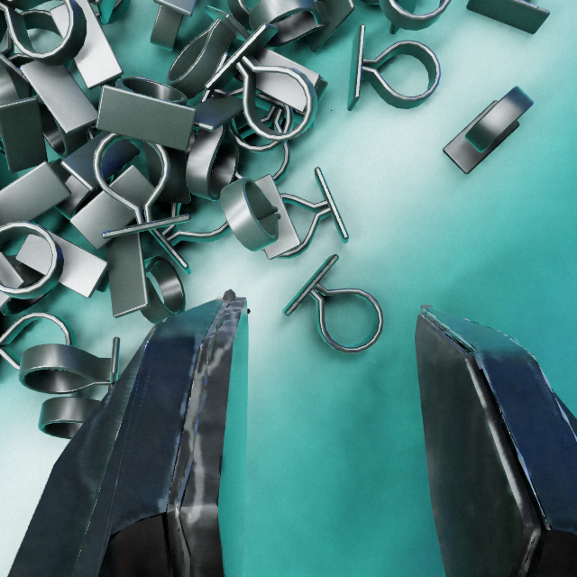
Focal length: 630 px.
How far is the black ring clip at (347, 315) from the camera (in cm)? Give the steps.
True size ≈ 1.8 cm
Endpoints: (307, 281), (376, 341)
Size in the image = √((376 − 307)² + (341 − 281)²) = 91 px
Depth = focal length × true size / size in the image = 630 × 1.8 / 91 = 12.5 cm
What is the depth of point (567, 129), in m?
0.127
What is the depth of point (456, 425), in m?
0.076
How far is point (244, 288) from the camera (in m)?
0.125
